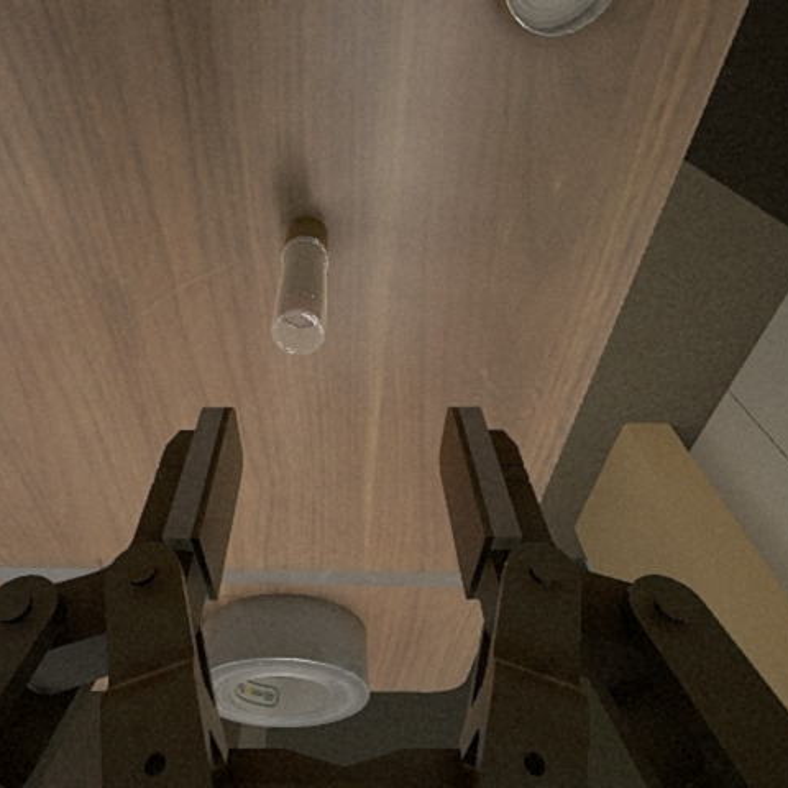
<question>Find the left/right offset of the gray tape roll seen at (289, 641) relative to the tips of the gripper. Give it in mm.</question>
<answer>36 millimetres to the left</answer>
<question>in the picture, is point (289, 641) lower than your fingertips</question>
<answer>yes</answer>
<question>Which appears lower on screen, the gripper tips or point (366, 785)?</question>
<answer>point (366, 785)</answer>
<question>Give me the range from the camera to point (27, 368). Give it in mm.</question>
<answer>around 269 millimetres</answer>
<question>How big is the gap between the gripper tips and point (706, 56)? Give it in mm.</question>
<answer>around 188 millimetres</answer>
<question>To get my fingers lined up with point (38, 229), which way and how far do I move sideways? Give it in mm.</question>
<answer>125 millimetres to the left</answer>
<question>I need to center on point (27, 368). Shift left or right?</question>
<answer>left</answer>
